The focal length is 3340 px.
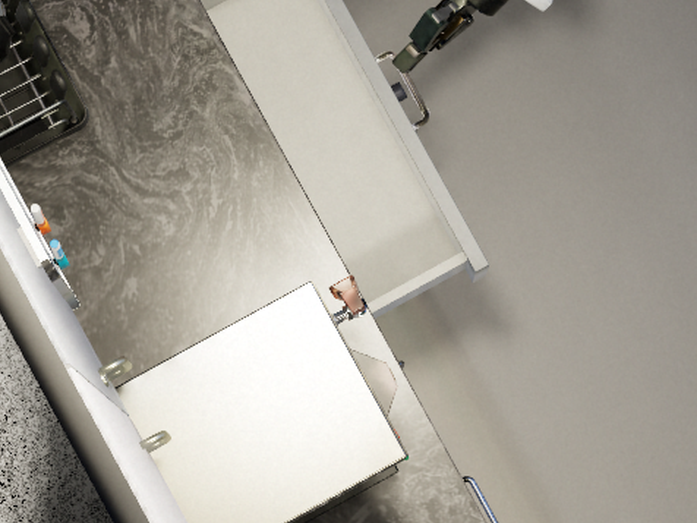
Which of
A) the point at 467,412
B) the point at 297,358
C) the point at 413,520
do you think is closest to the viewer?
the point at 297,358

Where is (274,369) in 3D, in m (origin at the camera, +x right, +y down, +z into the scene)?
(-0.076, 0.112, 3.453)

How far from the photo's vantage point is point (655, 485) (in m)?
4.741

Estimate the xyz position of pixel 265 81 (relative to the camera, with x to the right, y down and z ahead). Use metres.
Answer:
(-0.102, -0.222, 4.121)

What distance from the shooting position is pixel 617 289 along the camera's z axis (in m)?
4.766

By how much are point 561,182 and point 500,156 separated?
0.314 ft

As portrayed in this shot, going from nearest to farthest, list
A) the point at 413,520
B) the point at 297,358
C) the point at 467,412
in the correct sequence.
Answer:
the point at 297,358 < the point at 413,520 < the point at 467,412

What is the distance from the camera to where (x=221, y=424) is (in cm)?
344.7

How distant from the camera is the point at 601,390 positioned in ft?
15.593

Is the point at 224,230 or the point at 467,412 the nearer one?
the point at 224,230

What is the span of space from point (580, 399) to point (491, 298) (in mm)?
192

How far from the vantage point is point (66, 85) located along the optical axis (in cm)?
376.8

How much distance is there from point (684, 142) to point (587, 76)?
16.8 cm

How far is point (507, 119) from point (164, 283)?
1.009 metres

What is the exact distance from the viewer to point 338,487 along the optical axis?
11.295ft

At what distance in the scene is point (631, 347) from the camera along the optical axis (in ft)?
15.612

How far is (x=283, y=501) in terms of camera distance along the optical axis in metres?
3.441

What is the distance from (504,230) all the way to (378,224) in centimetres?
69.3

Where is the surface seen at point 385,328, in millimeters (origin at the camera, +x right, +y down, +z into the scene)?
(53, 96, 4757)

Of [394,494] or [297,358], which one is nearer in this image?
[297,358]

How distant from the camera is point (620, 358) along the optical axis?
4757 millimetres

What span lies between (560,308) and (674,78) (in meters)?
0.370

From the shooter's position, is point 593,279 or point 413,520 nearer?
point 413,520
